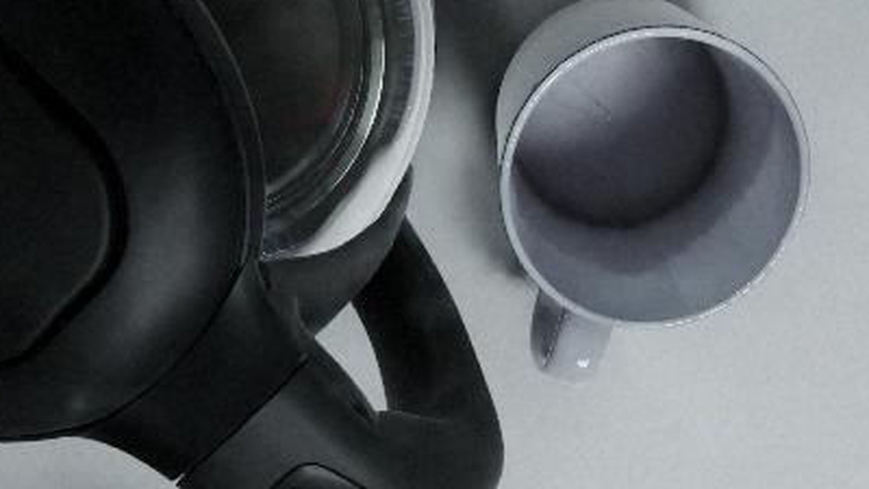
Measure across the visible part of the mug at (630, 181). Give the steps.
Physical span ≈ 8.8 cm
Edges: (500, 209), (807, 145)
Span in the image = √((807 - 500)² + (209 - 145)²) = 314 px
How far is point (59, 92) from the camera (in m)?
0.18
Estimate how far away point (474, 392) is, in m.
0.29
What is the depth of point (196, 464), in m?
0.22
